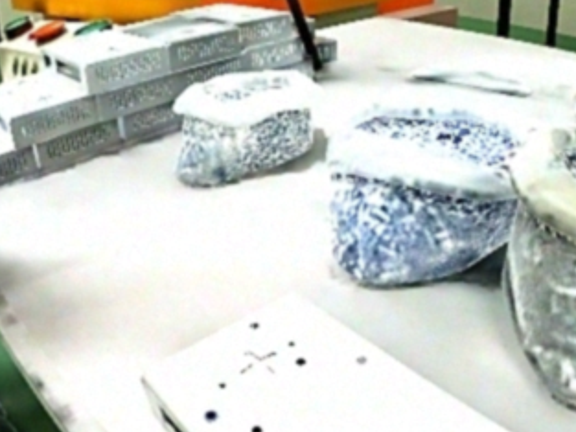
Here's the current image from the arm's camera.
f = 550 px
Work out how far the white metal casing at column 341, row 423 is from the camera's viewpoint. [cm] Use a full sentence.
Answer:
The white metal casing at column 341, row 423 has a depth from the camera of 18.2 centimetres.
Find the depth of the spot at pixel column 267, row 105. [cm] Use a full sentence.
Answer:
The spot at pixel column 267, row 105 lies at roughly 39.0 centimetres from the camera.
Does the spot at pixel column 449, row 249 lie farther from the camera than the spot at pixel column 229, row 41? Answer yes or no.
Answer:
No
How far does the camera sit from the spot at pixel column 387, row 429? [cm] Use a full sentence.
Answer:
Along the camera's viewing axis, the spot at pixel column 387, row 429 is 17.8 centimetres out.
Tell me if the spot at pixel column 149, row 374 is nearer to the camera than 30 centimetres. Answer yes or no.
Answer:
Yes
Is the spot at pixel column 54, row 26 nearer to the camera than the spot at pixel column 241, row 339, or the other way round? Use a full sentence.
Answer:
Looking at the spot at pixel column 241, row 339 and the spot at pixel column 54, row 26, what sits nearer the lens is the spot at pixel column 241, row 339.
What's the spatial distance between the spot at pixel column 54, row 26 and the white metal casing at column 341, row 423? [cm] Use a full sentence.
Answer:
The real-world distance between the spot at pixel column 54, row 26 and the white metal casing at column 341, row 423 is approximately 90.9 centimetres.
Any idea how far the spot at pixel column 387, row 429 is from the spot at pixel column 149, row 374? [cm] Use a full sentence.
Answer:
The distance from the spot at pixel column 387, row 429 to the spot at pixel column 149, row 374 is 9.4 centimetres.
